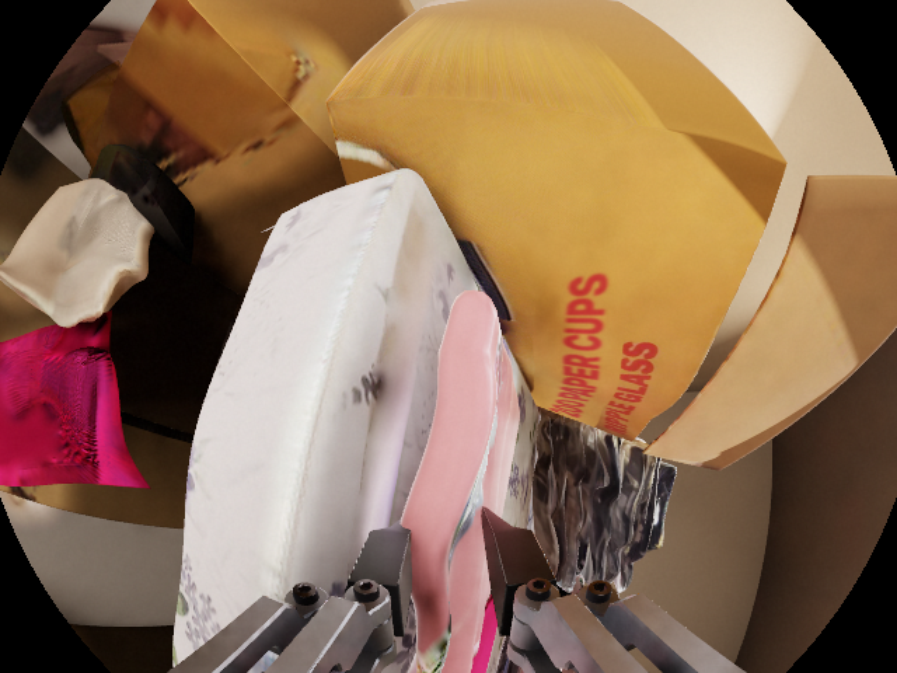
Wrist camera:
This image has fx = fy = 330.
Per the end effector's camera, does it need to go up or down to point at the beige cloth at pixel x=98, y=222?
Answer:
up
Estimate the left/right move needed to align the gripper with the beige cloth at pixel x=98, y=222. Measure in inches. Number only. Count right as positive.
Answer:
-15.1
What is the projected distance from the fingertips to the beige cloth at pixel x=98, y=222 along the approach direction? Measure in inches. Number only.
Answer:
2.5
